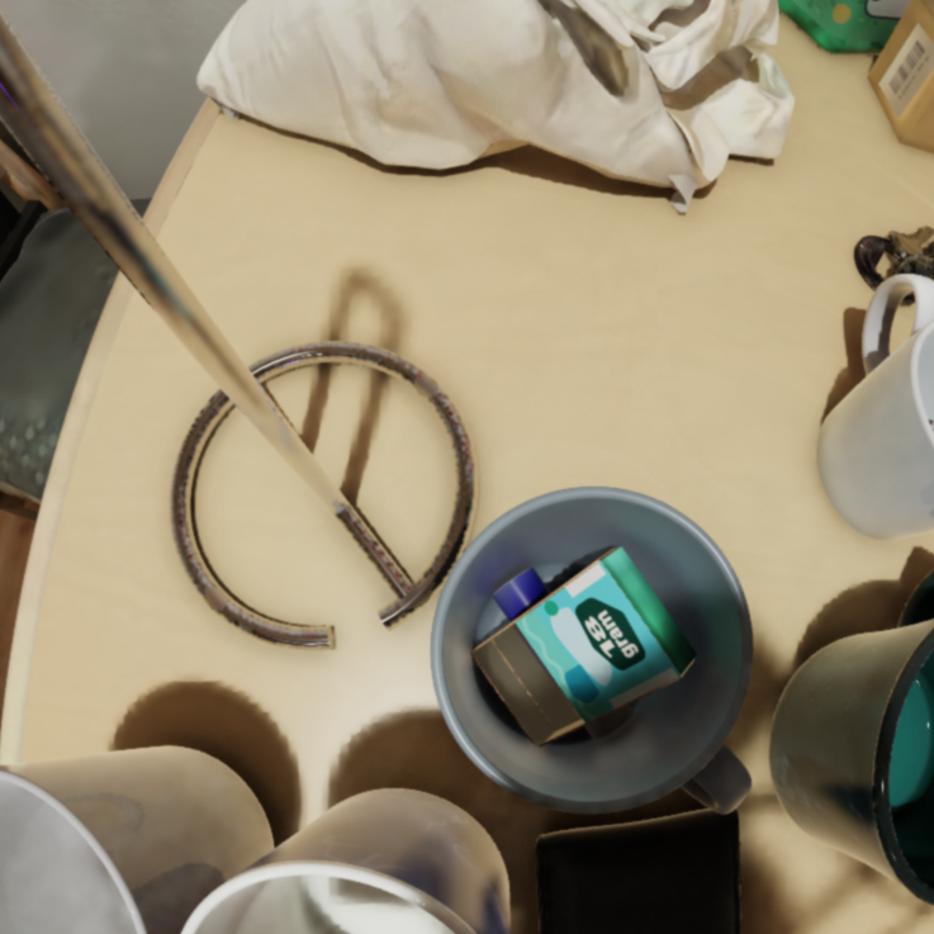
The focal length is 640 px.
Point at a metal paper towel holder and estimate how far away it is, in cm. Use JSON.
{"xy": [3, 76], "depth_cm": 4.5}
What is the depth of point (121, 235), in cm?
8.0
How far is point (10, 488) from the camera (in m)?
0.63
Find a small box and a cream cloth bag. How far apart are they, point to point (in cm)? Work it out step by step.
Small box: pixel (583, 681), depth ≈ 20.4 cm
Cream cloth bag: pixel (364, 47), depth ≈ 22.0 cm
Offset in the image plane ≈ 27.7 cm
Depth offset = 22.0 − 20.4 = 1.6 cm
Total distance = √(offset in the image plane² + depth offset²) = √(27.7² + 1.6²) = 27.7 cm
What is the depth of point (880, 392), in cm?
20.9
